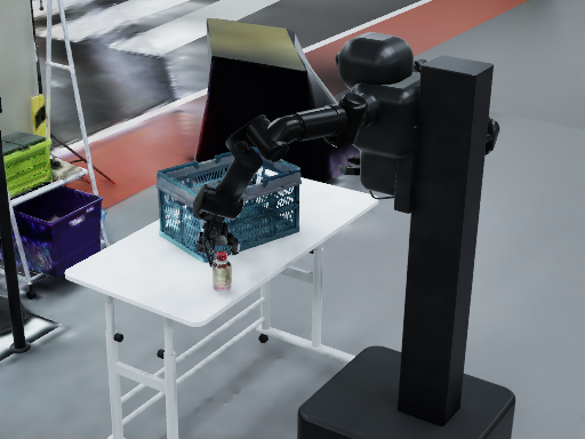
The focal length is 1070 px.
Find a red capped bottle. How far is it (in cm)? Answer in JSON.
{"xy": [218, 286], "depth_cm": 348.9}
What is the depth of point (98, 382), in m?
4.418
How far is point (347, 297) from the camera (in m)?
5.093
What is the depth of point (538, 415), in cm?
421.5
